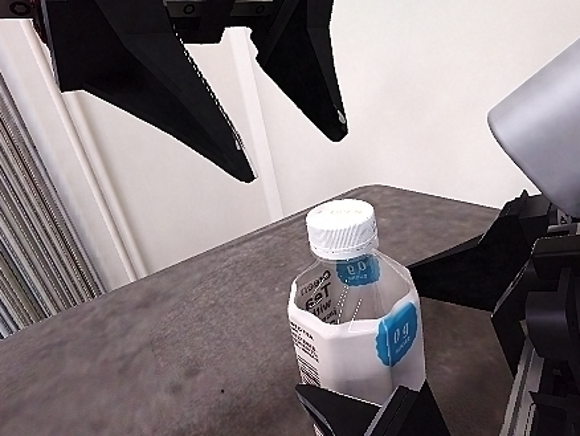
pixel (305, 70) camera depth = 0.163 m.
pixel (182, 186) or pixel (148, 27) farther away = Pixel (182, 186).
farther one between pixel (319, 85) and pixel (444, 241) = Pixel (444, 241).
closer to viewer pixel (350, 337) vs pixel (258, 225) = Pixel (350, 337).
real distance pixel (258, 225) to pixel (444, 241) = 0.911 m.
